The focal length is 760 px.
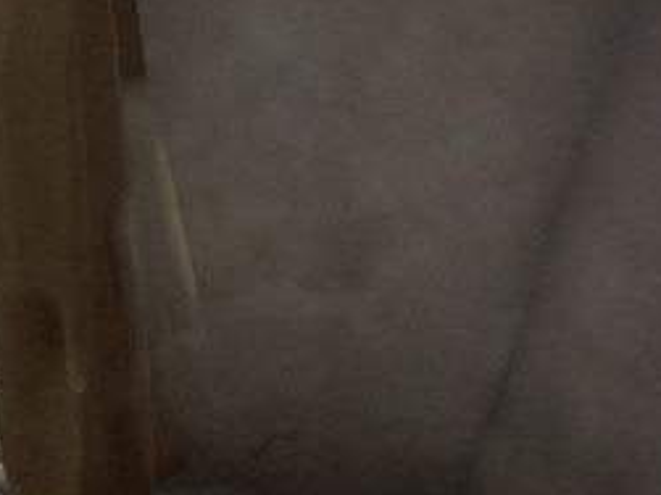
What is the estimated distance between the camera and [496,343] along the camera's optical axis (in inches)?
60.96

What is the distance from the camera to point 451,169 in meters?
1.28

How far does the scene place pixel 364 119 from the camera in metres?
1.19

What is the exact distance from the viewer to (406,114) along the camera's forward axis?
1.20 m

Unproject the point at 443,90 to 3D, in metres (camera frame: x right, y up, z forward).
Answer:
(0.154, 0.230, 1.184)

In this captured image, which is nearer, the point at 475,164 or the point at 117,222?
the point at 117,222

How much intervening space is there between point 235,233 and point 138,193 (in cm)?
20.8

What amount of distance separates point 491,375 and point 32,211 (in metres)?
1.04

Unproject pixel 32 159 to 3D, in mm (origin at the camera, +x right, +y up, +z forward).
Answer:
(-332, 99, 806)

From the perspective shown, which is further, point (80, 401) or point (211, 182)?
point (211, 182)

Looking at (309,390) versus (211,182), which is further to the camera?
(309,390)

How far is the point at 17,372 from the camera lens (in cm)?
100.7

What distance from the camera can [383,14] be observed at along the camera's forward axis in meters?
1.09

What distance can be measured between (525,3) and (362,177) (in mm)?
330

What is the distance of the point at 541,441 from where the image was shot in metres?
1.47

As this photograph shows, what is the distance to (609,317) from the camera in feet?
4.10

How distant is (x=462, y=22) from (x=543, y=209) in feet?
1.25
